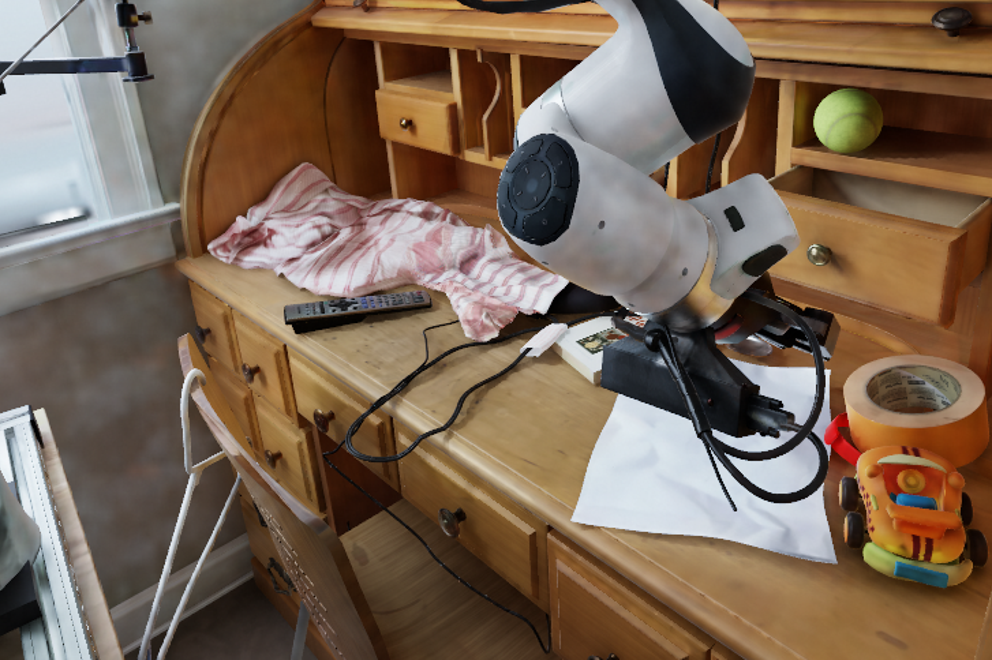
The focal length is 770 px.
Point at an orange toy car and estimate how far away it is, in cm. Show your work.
Location: (918, 512)
Edges: (881, 447), (932, 584)
Apparent span = √((932 − 881)² + (584 − 447)²) = 146 px
True span ≈ 10.8 cm
Distance from the camera = focal length × true span ÷ apparent span = 770 × 10.8 ÷ 146 = 57.0 cm
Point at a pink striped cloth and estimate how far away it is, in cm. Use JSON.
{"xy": [311, 222], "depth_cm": 129.1}
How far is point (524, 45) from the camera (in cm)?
105.7
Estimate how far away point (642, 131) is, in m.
0.512
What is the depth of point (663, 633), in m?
0.606
